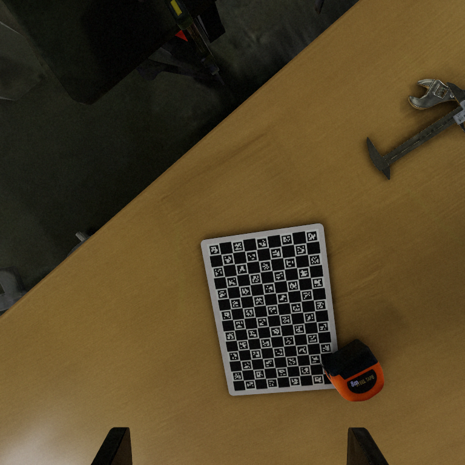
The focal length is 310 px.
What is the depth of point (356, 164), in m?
0.479
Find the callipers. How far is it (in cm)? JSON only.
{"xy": [400, 151], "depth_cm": 46.1}
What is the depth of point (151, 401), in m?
0.605
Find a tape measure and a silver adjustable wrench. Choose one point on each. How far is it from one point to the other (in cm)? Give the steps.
Tape measure: pixel (357, 366), depth ≈ 49.5 cm
Silver adjustable wrench: pixel (435, 85), depth ≈ 43.7 cm
Offset across the image ≈ 43.0 cm
Depth offset = 49.5 − 43.7 = 5.8 cm
Straight-line distance = √(offset across the image² + depth offset²) = √(43.0² + 5.8²) = 43.4 cm
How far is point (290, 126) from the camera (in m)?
0.479
